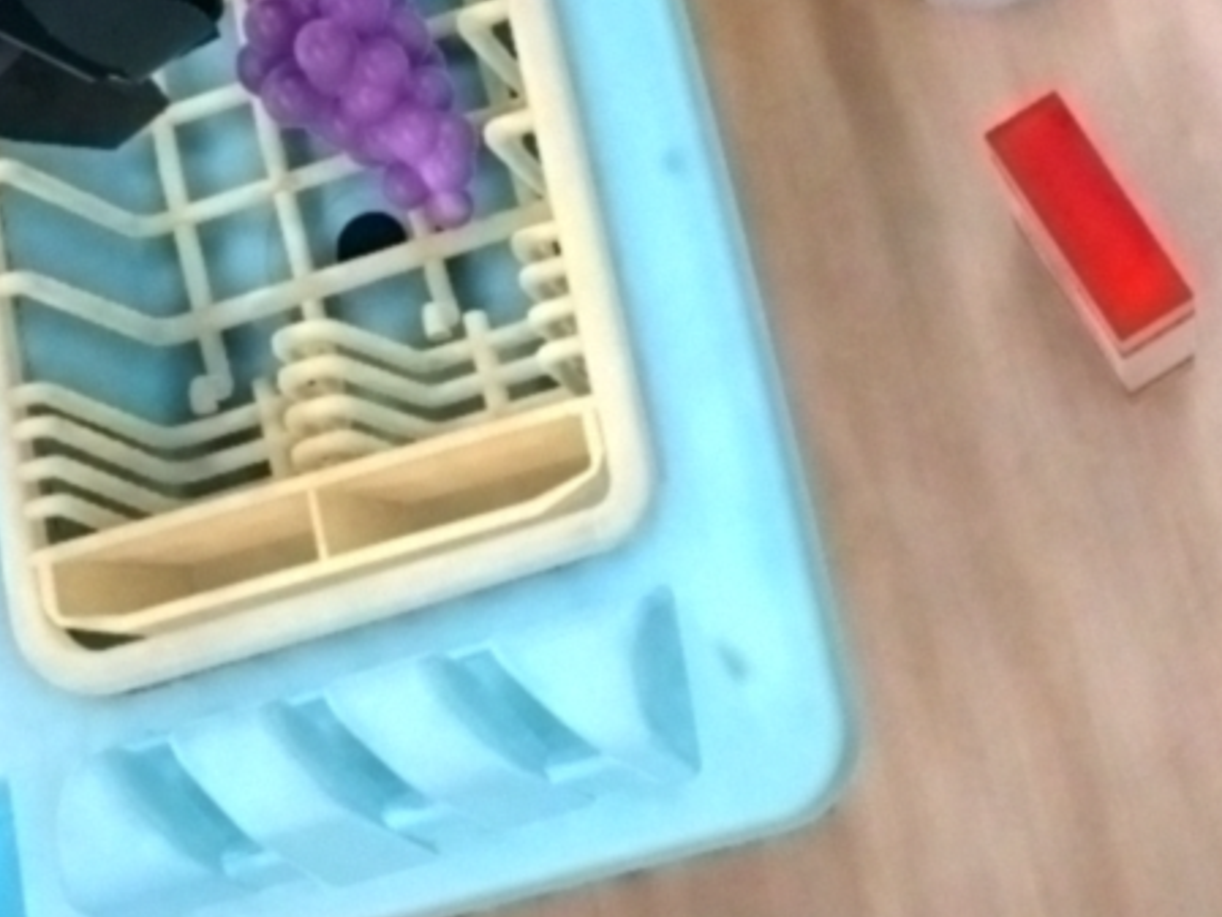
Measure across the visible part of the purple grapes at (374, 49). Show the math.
Real size ≈ 3.6 cm
Opposite edges: (313, 135), (410, 0)
Size in pixels = √((410 − 313)² + (135 − 0)²) = 166 px
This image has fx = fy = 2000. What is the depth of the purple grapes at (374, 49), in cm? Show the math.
Distance = focal length × real size / size in pixels = 2000 × 3.6 / 166 = 43.4 cm
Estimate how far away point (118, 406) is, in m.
0.428
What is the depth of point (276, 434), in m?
0.422
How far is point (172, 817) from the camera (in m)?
0.358
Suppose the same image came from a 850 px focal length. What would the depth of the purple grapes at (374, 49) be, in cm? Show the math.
Distance = focal length × real size / size in pixels = 850 × 3.6 / 166 = 18.4 cm
